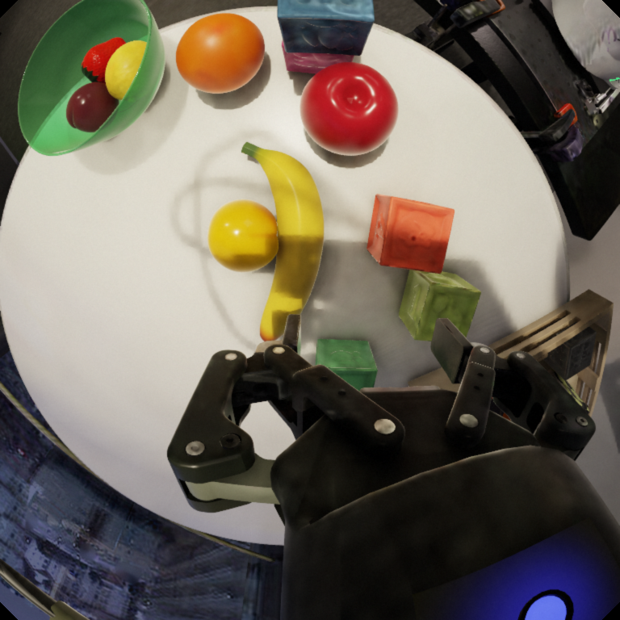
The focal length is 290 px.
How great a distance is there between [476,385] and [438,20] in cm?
45.5

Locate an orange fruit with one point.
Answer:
[238,43]

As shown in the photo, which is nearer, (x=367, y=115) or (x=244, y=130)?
(x=367, y=115)

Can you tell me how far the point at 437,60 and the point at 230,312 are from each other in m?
0.33

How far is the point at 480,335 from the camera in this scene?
11.90 inches

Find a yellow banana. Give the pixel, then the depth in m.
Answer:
[300, 219], 0.217 m

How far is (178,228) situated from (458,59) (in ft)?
5.13

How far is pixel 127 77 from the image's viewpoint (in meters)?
0.15

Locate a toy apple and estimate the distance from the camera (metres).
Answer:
(345, 106), 0.156 metres

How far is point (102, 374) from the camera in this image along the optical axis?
0.33m

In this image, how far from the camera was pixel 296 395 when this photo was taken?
9.7cm

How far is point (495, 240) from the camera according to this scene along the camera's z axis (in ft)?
0.85

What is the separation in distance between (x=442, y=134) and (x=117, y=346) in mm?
428

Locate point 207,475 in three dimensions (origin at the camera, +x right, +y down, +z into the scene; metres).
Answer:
(-0.026, 0.042, 0.064)

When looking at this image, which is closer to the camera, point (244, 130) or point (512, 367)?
point (512, 367)

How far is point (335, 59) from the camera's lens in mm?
167

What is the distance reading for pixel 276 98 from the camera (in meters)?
0.21

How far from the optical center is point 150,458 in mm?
399

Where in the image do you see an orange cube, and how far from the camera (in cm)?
(404,246), 21.3 cm

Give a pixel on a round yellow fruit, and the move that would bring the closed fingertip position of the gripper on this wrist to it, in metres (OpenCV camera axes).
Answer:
(232,245), offset (-0.091, -0.056, 0.039)

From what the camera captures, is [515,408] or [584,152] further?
[584,152]

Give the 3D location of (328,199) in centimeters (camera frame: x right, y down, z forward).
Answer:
(1.6, -9.7, 24.7)
